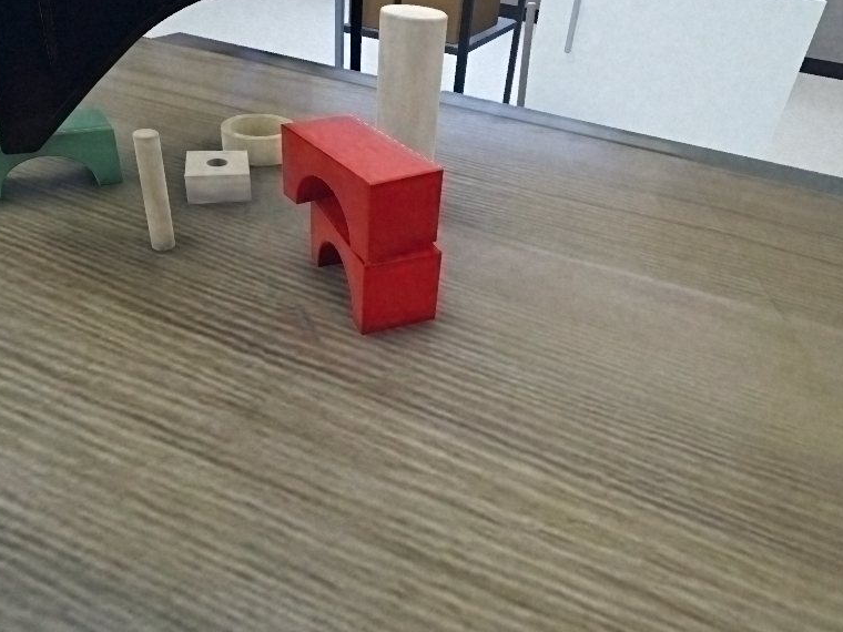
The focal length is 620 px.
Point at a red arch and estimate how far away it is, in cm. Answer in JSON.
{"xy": [381, 184], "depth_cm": 19.6}
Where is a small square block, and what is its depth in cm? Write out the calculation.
Position in the image: (212, 176)
Edges: (185, 177), (249, 177)
Span in the image = 249 - 185 = 64 px
Real span ≈ 2.8 cm
Depth = focal length · real span / span in the image = 620 · 2.8 / 64 = 27.1 cm
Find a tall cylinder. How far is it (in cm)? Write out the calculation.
Position in the image: (418, 67)
Edges: (377, 78), (441, 85)
Span in the image = √((441 - 377)² + (85 - 78)²) = 64 px
Real span ≈ 2.8 cm
Depth = focal length · real span / span in the image = 620 · 2.8 / 64 = 27.1 cm
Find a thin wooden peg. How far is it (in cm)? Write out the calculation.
Position in the image: (152, 201)
Edges: (144, 128), (164, 250)
Span in the image = √((164 - 144)² + (250 - 128)²) = 124 px
Real span ≈ 5.0 cm
Depth = focal length · real span / span in the image = 620 · 5.0 / 124 = 25.0 cm
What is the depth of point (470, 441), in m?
0.187
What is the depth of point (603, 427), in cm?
19.8
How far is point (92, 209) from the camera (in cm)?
27.9
